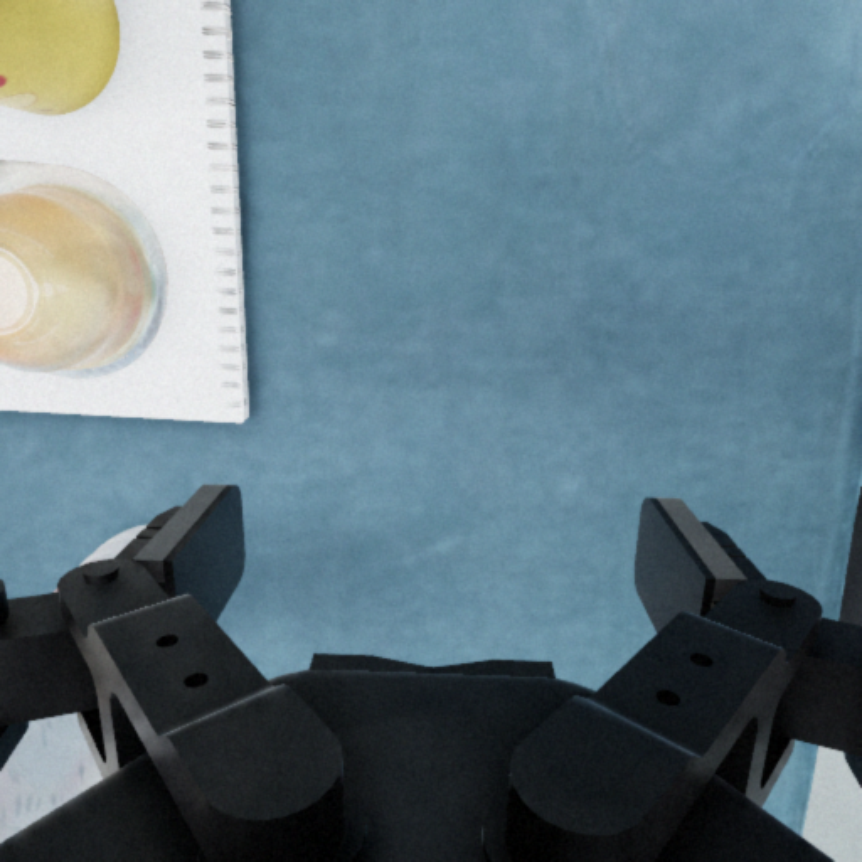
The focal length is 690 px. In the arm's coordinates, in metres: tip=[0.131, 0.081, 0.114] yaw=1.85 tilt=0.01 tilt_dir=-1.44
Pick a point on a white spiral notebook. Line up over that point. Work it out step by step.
White spiral notebook: pixel (177, 100)
Where the gripper would land: (447, 368)
Error right in the picture ≈ -0.112 m
Error up in the picture ≈ 0.109 m
Picture right, in the arm's axes = (cos(yaw), sin(yaw)) = (cos(1.85), sin(1.85)) = (-0.276, 0.961)
Picture up, in the arm's axes = (-sin(yaw), cos(yaw)) = (-0.961, -0.276)
Move = error right × picture right + error up × picture up = -0.112 × (-0.276, 0.961) + 0.109 × (-0.961, -0.276) = (-0.074, -0.138) m
Goal = tip + move = (0.131, 0.081) + (-0.074, -0.138) = (0.057, -0.057) m
Length of the move = √((-0.074)² + (-0.138)²) = 0.157 m
Lined up to begin with (within 0.02 m)? 0.157 ≥ 0.02, so no
